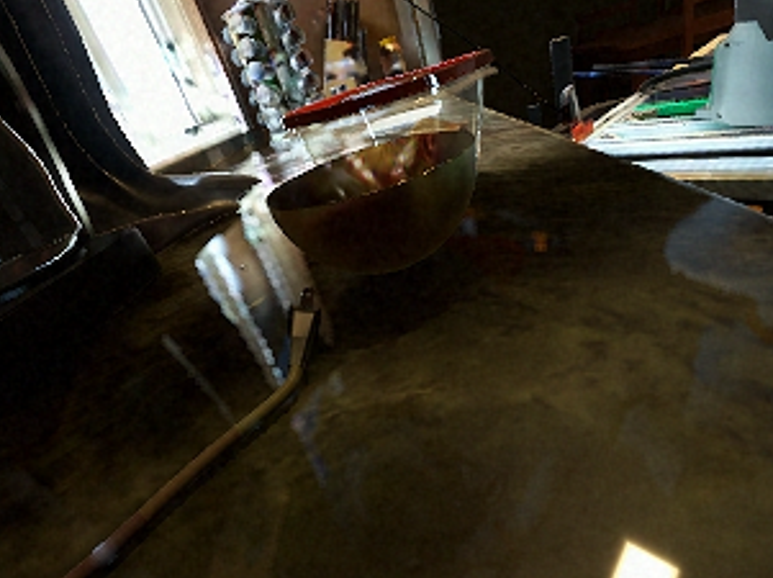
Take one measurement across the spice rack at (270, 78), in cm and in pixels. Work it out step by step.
Actual span ~ 19.8 cm
Edges: (241, 75), (307, 50)
Span in pixels = sqrt((307 - 241)**2 + (75 - 50)**2) = 71 px
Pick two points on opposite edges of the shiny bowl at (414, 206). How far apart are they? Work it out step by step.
Actual span ~ 9.7 cm
Edges: (290, 239), (474, 177)
Span in pixels = sqrt((474 - 290)**2 + (239 - 177)**2) = 194 px
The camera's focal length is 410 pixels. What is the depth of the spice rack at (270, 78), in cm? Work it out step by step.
Distance = focal length * actual span / span in pixels = 410 * 19.8 / 71 = 114.3 cm
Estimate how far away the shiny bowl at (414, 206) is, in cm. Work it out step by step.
Distance = focal length * actual span / span in pixels = 410 * 9.7 / 194 = 20.5 cm
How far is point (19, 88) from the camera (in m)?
0.325
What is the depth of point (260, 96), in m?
1.125
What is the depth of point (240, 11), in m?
1.088
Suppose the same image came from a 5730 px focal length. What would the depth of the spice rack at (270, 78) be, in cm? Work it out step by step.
Distance = focal length * actual span / span in pixels = 5730 * 19.8 / 71 = 1597.9 cm
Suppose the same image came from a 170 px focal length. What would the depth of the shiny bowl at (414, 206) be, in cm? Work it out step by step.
Distance = focal length * actual span / span in pixels = 170 * 9.7 / 194 = 8.5 cm
